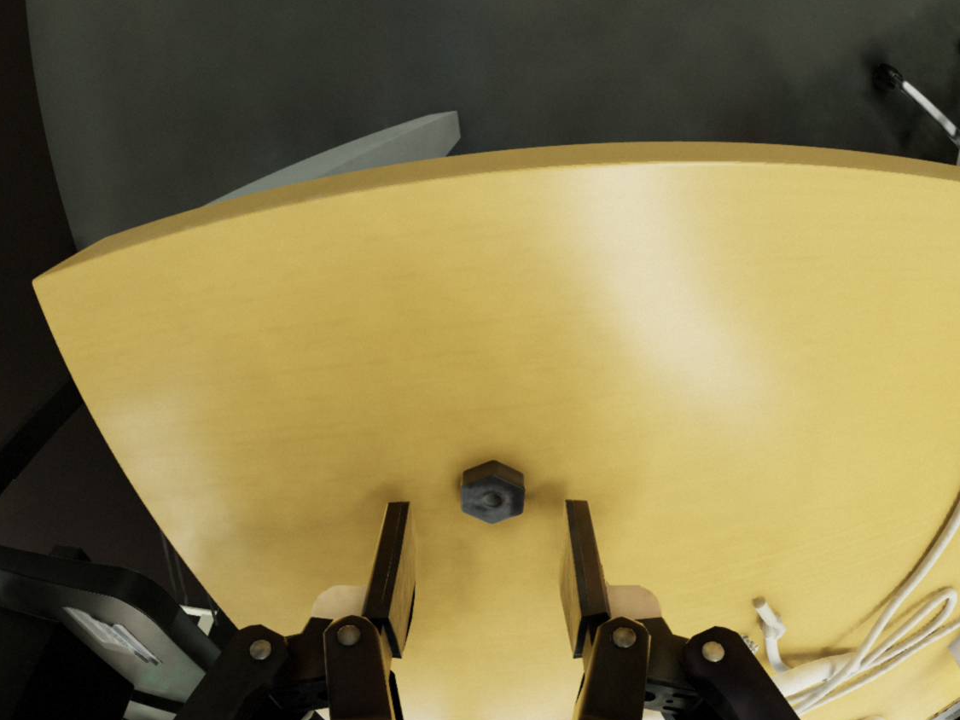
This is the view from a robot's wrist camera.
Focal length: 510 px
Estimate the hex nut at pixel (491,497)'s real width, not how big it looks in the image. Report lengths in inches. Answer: 0.7 inches
